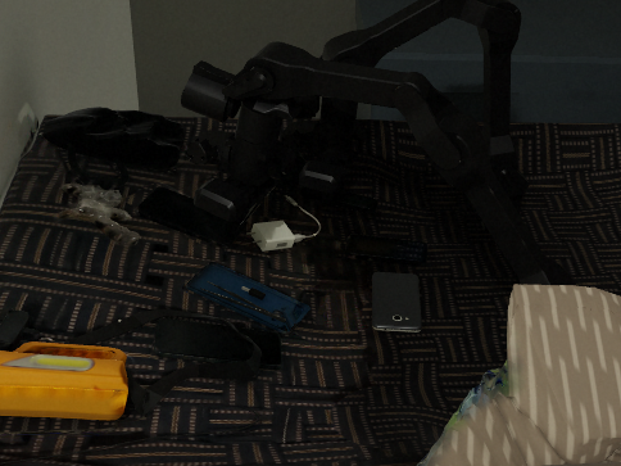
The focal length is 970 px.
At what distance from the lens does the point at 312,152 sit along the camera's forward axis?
1568 millimetres

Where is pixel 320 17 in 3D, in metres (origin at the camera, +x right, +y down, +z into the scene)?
(0.029, -0.610, 2.766)

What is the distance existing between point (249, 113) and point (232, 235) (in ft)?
1.147

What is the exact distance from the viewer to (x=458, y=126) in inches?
47.30

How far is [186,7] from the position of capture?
9.004 ft

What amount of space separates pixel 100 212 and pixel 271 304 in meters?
0.308

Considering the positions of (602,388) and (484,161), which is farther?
(484,161)

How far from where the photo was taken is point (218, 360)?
1.324 metres

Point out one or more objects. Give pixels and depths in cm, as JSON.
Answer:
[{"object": "white charger", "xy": [281, 233], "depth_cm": 159.4}, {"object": "dark grey strap", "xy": [207, 370], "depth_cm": 129.5}, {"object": "dark grey charger", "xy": [16, 322], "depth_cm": 129.2}, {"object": "yellow torch", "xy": [26, 379], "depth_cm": 115.0}]

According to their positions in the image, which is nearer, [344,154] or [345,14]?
[344,154]

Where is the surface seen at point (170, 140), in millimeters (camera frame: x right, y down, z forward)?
(-239, -159, 1714)

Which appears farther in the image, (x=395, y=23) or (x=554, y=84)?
(x=554, y=84)

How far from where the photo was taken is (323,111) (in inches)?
60.19

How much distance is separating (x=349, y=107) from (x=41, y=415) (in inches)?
25.47

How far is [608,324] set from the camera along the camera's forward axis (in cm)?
84.4

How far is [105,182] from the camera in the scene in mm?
1631

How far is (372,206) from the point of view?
63.68 inches

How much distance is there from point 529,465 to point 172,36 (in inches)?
85.78
